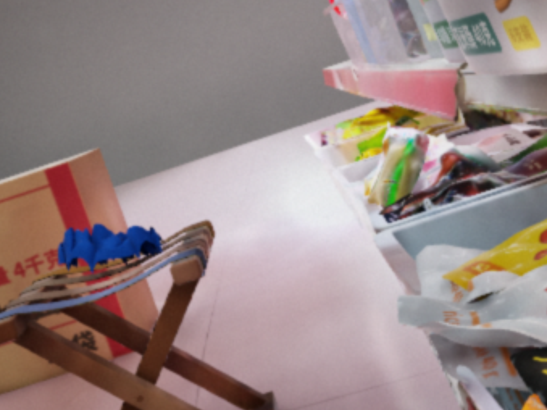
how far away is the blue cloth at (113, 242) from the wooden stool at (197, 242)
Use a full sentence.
A string stretched from the wooden stool at (197, 242) to the blue cloth at (113, 242) would measure 10.9 centimetres.
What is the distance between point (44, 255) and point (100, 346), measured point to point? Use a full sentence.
The direct distance between point (44, 255) and point (100, 346) works out to 22.2 centimetres.
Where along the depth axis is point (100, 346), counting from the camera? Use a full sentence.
Looking through the camera, point (100, 346) is about 190.2 centimetres away.
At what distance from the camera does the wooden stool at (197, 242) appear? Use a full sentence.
From the lens, the wooden stool at (197, 242) is about 110.9 centimetres away.
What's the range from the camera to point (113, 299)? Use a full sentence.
The camera is separated from point (113, 299) by 188.4 centimetres.
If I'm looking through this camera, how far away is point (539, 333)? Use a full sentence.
Point (539, 333) sits 43.0 centimetres from the camera.
